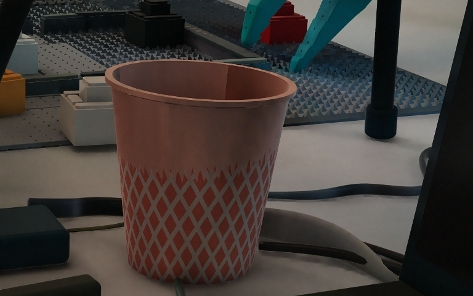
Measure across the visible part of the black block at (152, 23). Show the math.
True span ≈ 4.4 cm
Endpoints: (125, 23), (184, 23)
Span in the image = 184 − 125 = 59 px
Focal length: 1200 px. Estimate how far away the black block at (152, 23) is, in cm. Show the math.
Depth = focal length × true span / span in the image = 1200 × 4.4 / 59 = 89.5 cm
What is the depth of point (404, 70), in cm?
82.6
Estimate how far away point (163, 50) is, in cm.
84.6
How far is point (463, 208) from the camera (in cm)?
41.7
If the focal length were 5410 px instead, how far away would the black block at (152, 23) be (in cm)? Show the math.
Depth = focal length × true span / span in the image = 5410 × 4.4 / 59 = 403.5 cm
